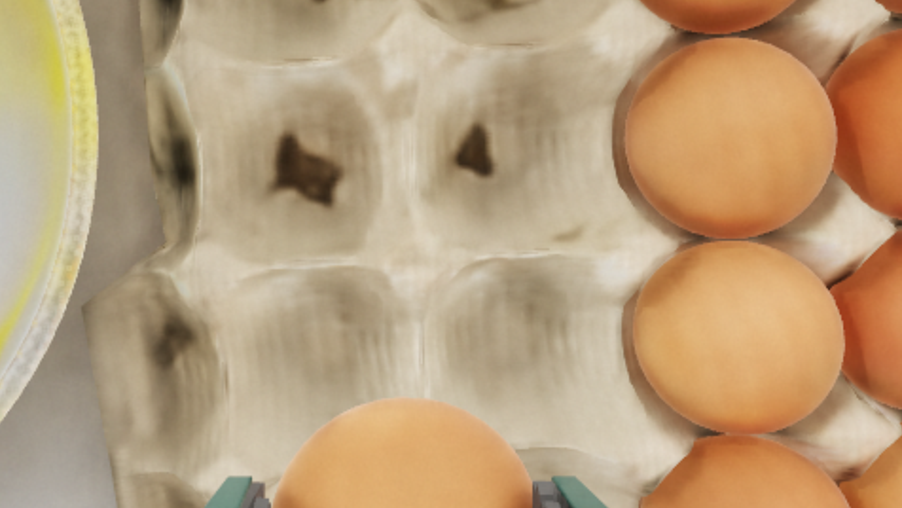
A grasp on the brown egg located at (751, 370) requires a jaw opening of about 4.7 cm.
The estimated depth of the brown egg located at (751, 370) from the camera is 25.1 cm.
